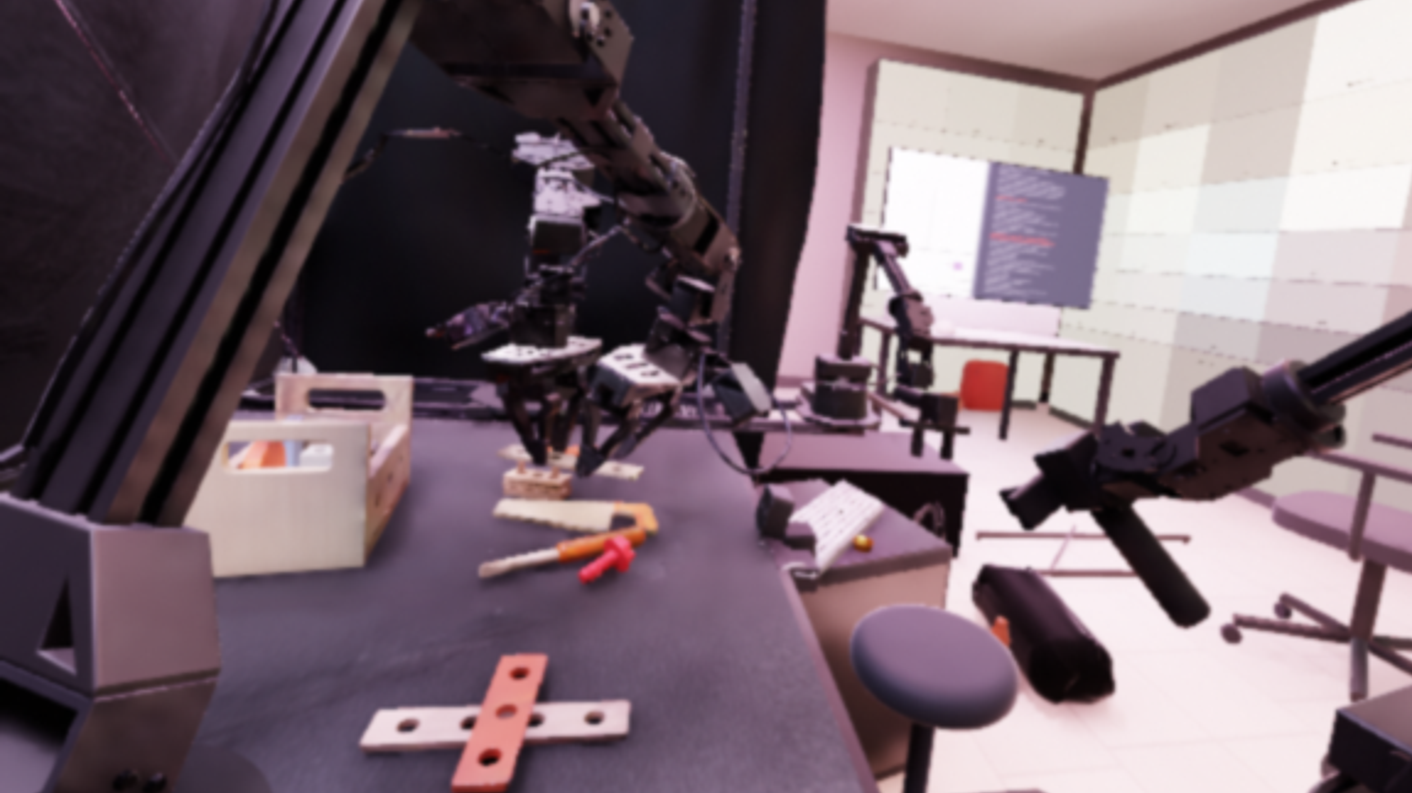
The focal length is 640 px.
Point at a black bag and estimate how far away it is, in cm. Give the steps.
Location: (1076, 661)
Opposite edges: (982, 569), (1098, 701)
Size in pixels = sqrt((1098 - 982)**2 + (701 - 569)**2) = 176 px
True size ~ 47.2 cm
Depth = focal length * true size / size in pixels = 640 * 47.2 / 176 = 171.6 cm
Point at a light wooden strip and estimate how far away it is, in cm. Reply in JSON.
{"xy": [433, 723], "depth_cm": 38.5}
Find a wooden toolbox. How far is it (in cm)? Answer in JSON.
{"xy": [352, 492], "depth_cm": 54.6}
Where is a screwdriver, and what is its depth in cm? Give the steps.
Location: (588, 546)
Opposite edges: (479, 572), (645, 534)
Size in pixels = sqrt((645 - 479)**2 + (572 - 534)**2) = 170 px
True size ~ 15.1 cm
Depth = focal length * true size / size in pixels = 640 * 15.1 / 170 = 56.8 cm
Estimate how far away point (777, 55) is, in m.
1.233
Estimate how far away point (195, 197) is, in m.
0.208
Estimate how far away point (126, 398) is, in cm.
18.0
